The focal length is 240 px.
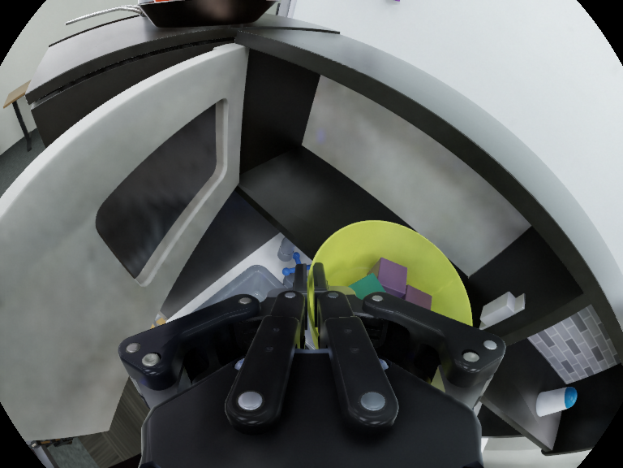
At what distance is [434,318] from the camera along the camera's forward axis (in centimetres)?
7.6

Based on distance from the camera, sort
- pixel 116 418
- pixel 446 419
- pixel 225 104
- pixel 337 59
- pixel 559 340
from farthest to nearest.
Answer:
pixel 116 418, pixel 559 340, pixel 225 104, pixel 337 59, pixel 446 419

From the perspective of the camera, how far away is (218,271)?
38.4 centimetres

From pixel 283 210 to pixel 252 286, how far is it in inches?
9.82

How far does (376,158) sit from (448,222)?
0.11 m

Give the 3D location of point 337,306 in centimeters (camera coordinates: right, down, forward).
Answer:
(1.0, 2.7, 8.9)

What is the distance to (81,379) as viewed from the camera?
72mm

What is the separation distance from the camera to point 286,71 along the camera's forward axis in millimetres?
202

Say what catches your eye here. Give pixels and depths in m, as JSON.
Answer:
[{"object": "pan", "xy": [189, 15], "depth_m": 0.102}]

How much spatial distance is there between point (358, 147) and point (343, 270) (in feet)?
0.51

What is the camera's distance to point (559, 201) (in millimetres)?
94

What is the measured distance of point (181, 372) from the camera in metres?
0.06

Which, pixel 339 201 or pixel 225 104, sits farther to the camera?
pixel 339 201

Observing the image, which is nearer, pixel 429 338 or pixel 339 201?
pixel 429 338

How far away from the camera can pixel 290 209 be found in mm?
252

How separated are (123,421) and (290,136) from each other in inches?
56.15

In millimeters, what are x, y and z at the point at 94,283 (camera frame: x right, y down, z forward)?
(-105, 24, 83)

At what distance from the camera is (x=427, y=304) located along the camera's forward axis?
160 mm
